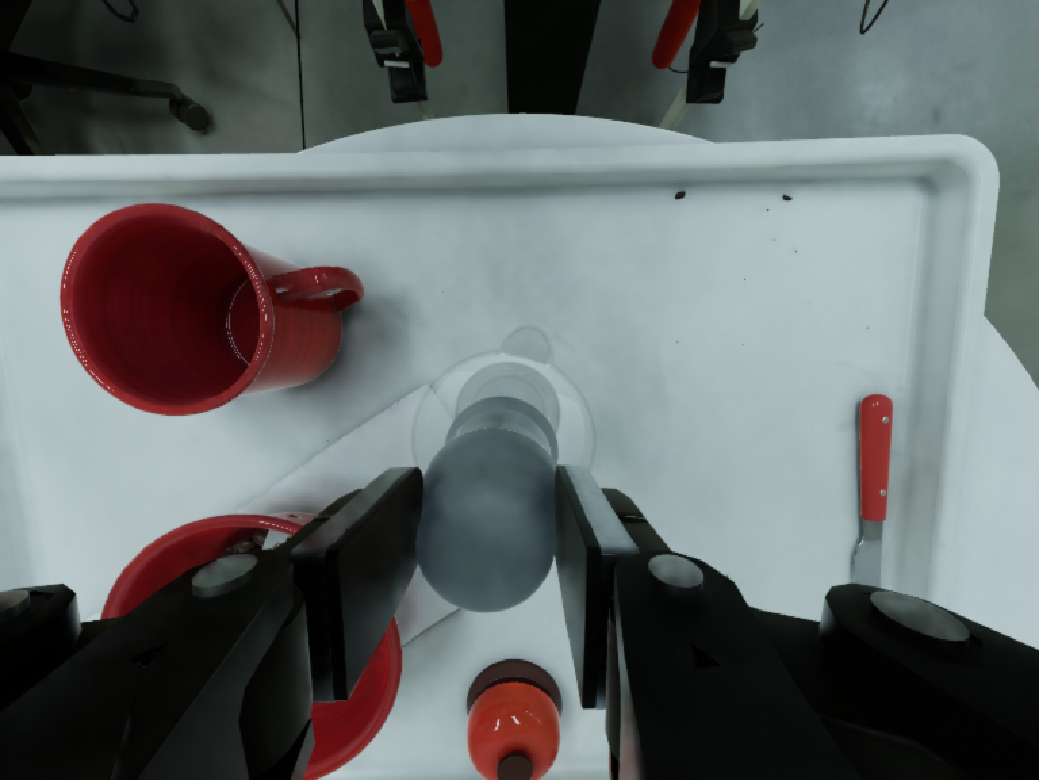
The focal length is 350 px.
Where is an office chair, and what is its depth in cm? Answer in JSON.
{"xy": [11, 91], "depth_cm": 76.8}
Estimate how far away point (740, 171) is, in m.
0.210
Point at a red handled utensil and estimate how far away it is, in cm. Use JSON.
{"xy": [878, 462], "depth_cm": 23.4}
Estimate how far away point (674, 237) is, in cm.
22.8
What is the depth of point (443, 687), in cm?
26.1
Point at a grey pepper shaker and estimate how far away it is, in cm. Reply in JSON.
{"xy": [478, 519], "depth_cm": 6.6}
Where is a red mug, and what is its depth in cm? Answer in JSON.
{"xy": [187, 350], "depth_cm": 20.2}
